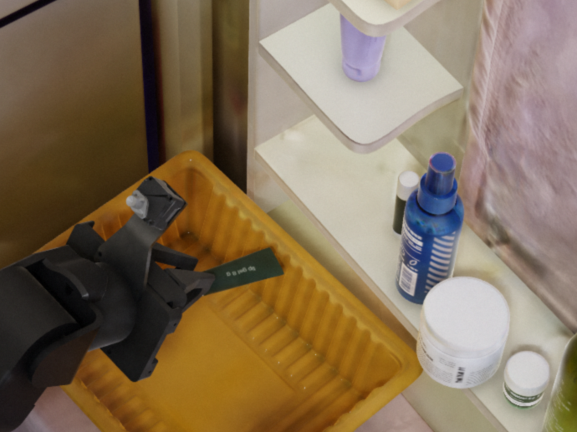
distance camera to the white cream jar at [443, 373]: 134 cm.
depth of the point at [147, 415]: 144 cm.
the blue spray bottle at [433, 258] distance from viewpoint: 134 cm.
the green oil bottle at [576, 414] to the white cream jar at [443, 373] straight line: 11 cm.
the green oil bottle at [576, 414] vs the point at [150, 17] nearer camera: The green oil bottle at [576, 414].
sensor-to-point at [441, 424] distance: 145 cm.
